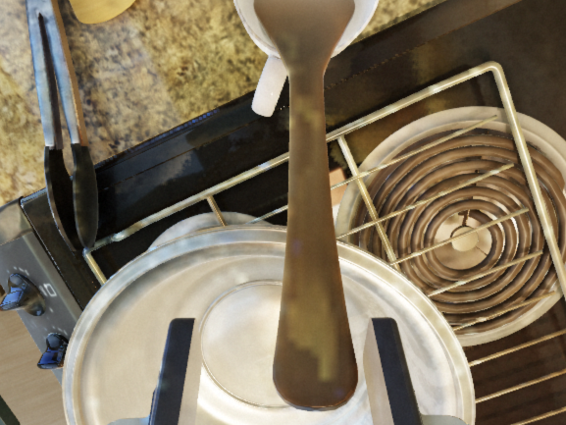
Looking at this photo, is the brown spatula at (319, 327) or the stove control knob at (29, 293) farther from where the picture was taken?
The stove control knob.
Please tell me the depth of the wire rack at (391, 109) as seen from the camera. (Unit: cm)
35.5 cm.
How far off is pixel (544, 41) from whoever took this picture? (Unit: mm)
360 mm.
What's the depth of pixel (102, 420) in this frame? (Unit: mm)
269 mm.
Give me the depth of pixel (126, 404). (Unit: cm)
28.8 cm.
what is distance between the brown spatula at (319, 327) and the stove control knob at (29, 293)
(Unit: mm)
413 mm.
